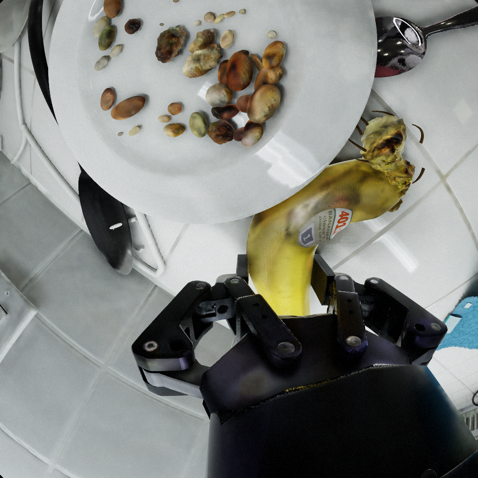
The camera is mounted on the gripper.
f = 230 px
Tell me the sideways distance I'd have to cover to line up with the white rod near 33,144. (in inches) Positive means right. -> -10.1
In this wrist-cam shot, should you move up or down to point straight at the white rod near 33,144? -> up
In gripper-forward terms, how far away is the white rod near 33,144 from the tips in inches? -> 1.4
